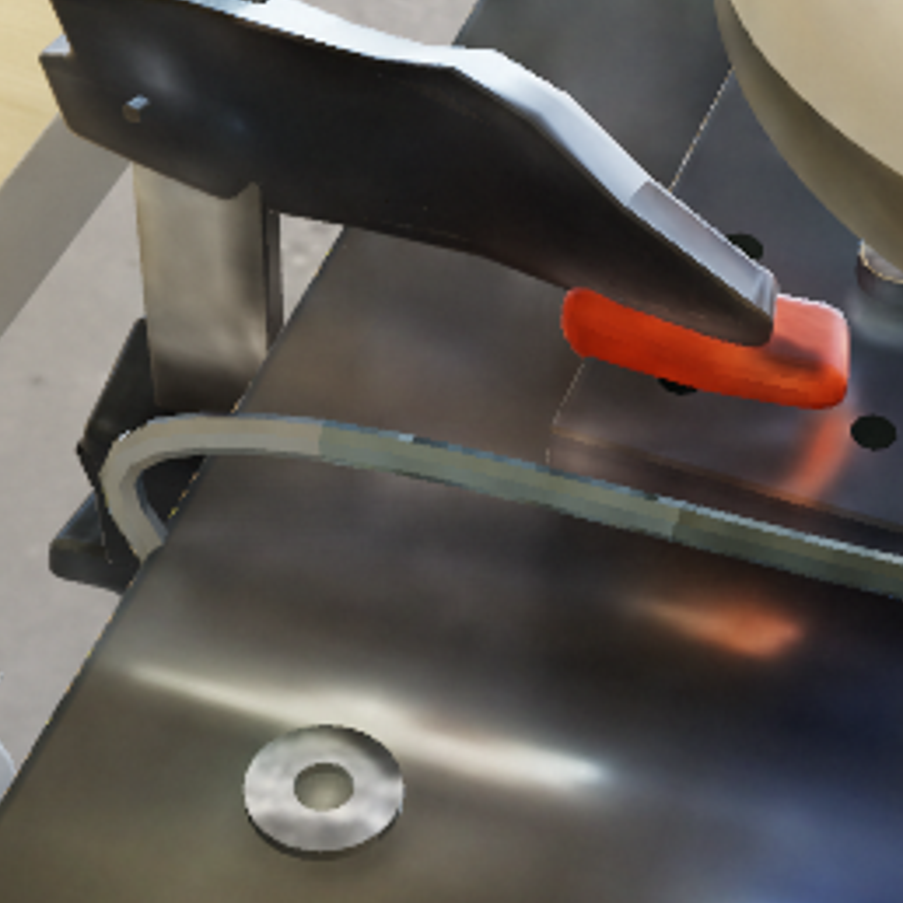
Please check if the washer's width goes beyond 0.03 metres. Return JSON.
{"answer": false}
